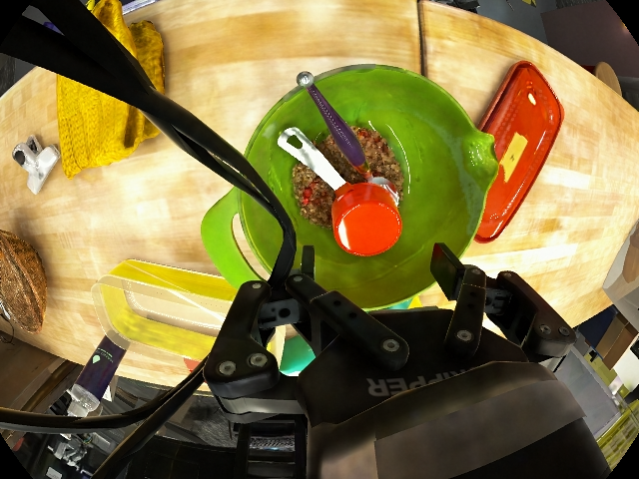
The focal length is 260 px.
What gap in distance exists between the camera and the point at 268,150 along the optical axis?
7.51 inches

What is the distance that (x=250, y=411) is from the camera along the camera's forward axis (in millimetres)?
71

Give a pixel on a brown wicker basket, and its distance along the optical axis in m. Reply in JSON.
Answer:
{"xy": [39, 283], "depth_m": 0.231}

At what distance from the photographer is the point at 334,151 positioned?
0.225 m

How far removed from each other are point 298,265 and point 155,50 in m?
0.256

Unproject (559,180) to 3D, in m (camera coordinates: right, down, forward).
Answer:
(0.361, -0.089, 0.260)

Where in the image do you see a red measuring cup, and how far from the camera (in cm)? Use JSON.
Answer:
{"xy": [365, 213], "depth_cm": 20.6}

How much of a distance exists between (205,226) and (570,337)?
0.728 feet

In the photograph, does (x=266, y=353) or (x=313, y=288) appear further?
(x=313, y=288)

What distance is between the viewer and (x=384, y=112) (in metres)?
0.202

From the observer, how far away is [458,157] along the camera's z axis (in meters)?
0.189

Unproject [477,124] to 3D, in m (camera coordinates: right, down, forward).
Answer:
(0.177, -0.129, 0.230)

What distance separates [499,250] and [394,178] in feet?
0.680

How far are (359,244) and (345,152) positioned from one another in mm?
86

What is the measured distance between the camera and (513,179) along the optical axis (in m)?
0.242

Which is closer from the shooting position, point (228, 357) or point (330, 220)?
point (228, 357)

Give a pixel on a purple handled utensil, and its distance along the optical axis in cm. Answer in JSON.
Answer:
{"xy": [342, 129], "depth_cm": 16.0}

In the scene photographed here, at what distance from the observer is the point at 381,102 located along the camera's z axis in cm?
19.1

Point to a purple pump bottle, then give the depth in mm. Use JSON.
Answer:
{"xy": [103, 372], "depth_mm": 246}

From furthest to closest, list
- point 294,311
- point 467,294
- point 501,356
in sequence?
point 294,311 > point 467,294 > point 501,356

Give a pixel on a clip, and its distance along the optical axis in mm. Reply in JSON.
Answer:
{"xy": [44, 163], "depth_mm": 186}

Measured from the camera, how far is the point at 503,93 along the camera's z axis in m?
0.206
